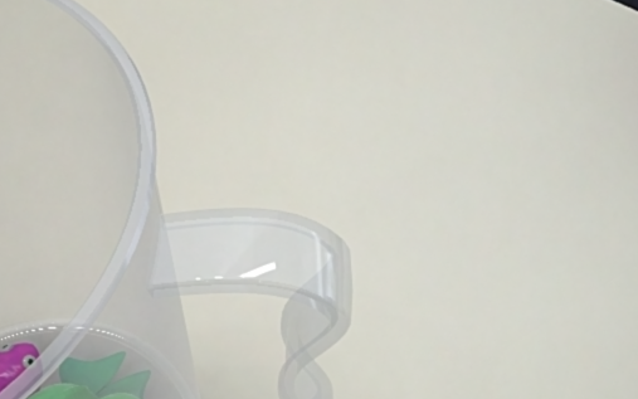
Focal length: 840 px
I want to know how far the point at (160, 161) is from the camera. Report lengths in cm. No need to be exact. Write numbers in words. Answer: Twenty-six centimetres
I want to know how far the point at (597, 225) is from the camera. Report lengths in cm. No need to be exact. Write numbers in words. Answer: Twenty-five centimetres
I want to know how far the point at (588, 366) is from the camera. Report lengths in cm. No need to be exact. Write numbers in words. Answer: Twenty-two centimetres
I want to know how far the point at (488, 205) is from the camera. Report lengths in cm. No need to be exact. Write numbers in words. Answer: Twenty-five centimetres
